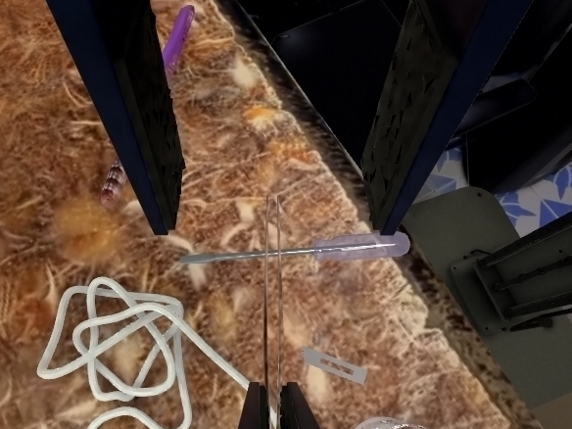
**Question:** Which way and how far, horizontally and vertically, to line the fingers up with the white cable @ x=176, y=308?
**Answer:** 5.3 cm to the left, 3.2 cm up

**Question:** Which way and how far, horizontally and vertically, to line the fingers up with the purple toothbrush @ x=186, y=18?
**Answer:** 6.3 cm to the left, 25.6 cm up

**Question:** Which way and how far, horizontally and vertically, to line the fingers up with the clear handled screwdriver @ x=377, y=242?
**Answer:** 7.0 cm to the right, 7.2 cm up

